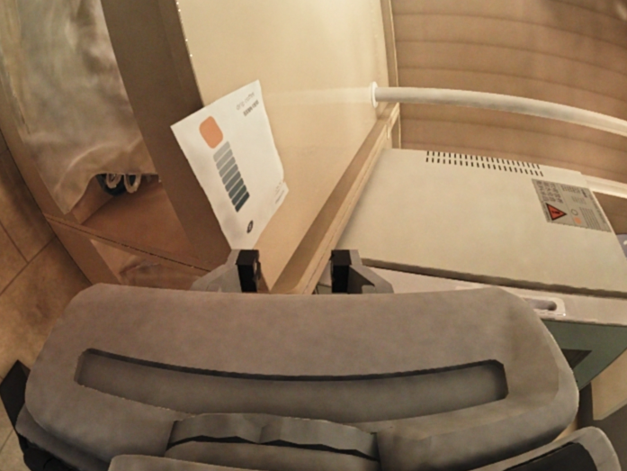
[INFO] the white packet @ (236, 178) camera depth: 0.21 m.
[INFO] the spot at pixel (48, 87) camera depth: 0.33 m.
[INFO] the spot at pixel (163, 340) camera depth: 0.09 m.
